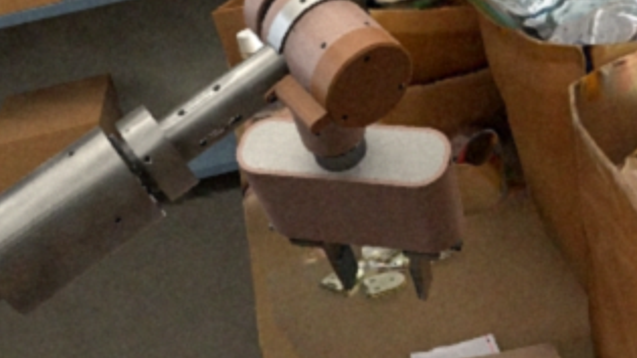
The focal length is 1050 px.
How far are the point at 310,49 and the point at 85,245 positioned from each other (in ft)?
0.50

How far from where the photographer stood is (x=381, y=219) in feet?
2.32

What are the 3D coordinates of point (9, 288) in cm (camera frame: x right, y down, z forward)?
(-15.3, 5.4, 52.7)

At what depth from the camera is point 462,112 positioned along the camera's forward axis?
1135mm

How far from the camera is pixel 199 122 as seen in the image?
0.55 meters

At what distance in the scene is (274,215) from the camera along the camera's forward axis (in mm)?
745

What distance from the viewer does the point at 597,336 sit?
0.77 meters

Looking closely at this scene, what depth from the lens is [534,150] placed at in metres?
0.92

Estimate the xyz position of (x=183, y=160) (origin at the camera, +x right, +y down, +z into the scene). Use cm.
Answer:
(-6.9, -0.9, 54.2)

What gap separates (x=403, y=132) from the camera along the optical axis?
69.3 cm

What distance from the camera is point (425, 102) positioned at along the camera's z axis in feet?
3.69

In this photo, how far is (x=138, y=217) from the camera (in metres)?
0.54

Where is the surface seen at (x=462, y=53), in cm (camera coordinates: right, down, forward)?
(15.3, -13.4, 110.7)
